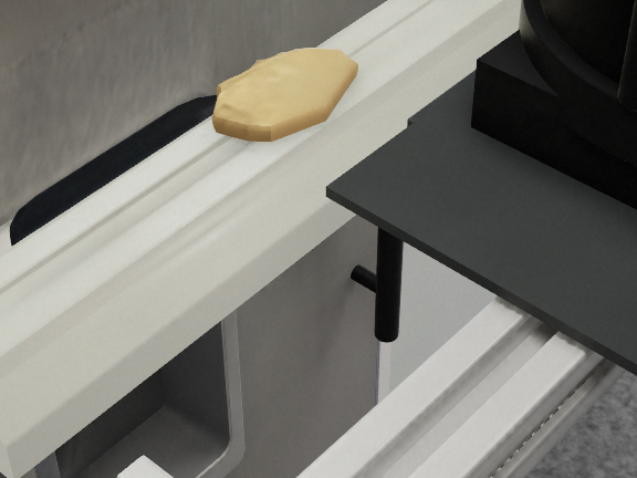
the point at x=611, y=345 depth (from camera)	218 millimeters
range to the point at x=503, y=380	226 millimeters
the point at x=536, y=165 depth estimate	252 millimeters
distance from camera to the point at x=87, y=464	578 millimeters
the point at x=79, y=453 camera range	568 millimeters
the point at x=619, y=6 range from camera	223 millimeters
the point at x=634, y=424 distance from viewpoint	990 millimeters
